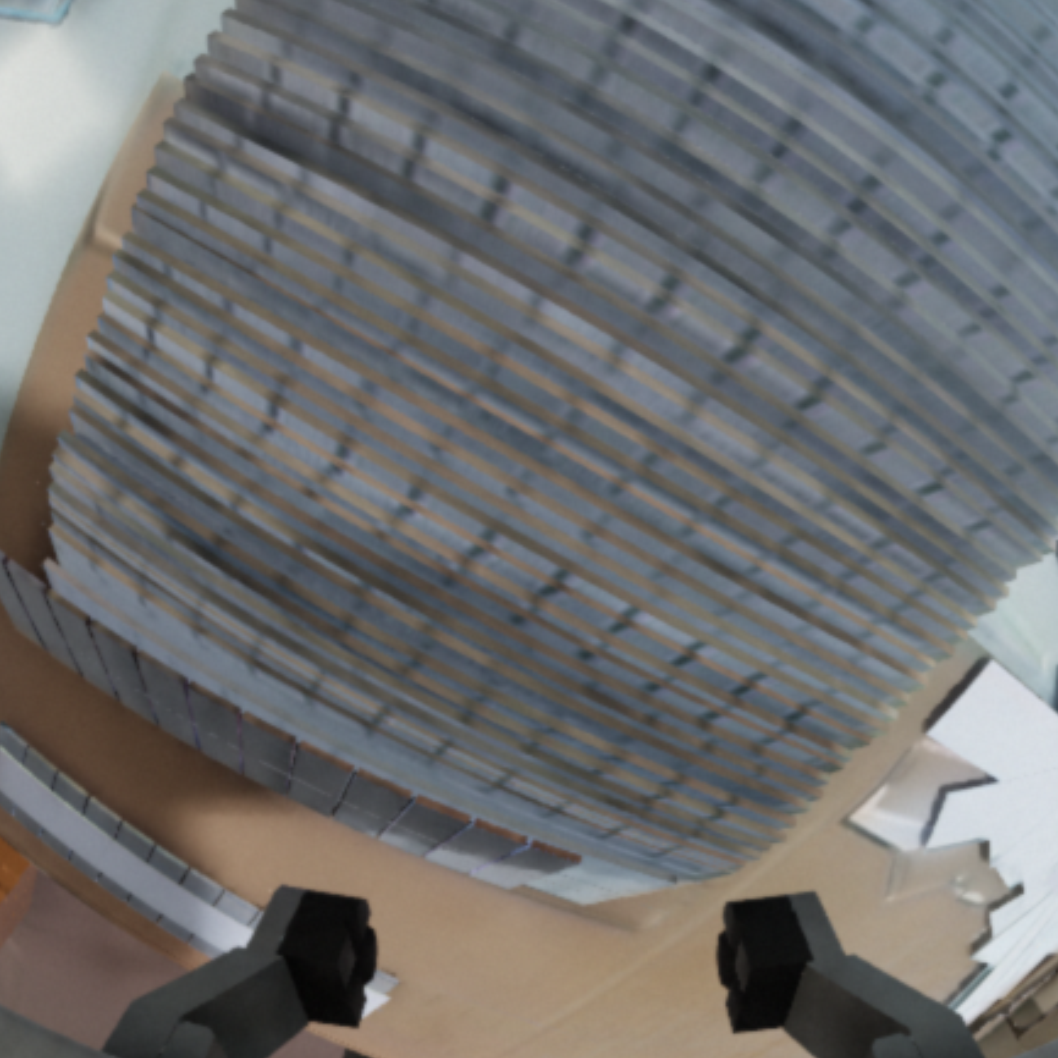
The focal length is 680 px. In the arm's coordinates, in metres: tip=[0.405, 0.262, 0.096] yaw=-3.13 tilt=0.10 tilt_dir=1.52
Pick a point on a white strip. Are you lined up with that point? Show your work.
White strip: pixel (157, 885)
Spot straight below the gripper: (548, 862)
Gap right in the image ≈ -0.107 m
Gap up in the image ≈ -0.048 m
Image right, in the arm's axes = (cos(yaw), sin(yaw)) = (cos(-3.13), sin(-3.13)) = (-1.000, -0.012)
Image up, in the arm's axes = (-sin(yaw), cos(yaw)) = (0.012, -1.000)
Move = gap right · image right + gap up · image up = -0.107 · (-1.000, -0.012) + (-0.048) · (0.012, -1.000) = (0.106, 0.049) m
Goal = tip + move = (0.405, 0.262) + (0.106, 0.049) = (0.511, 0.311) m
Distance to move = √(0.106² + 0.049²) = 0.117 m
Lined up (within 0.02 m)? 0.117 ≥ 0.02, so no
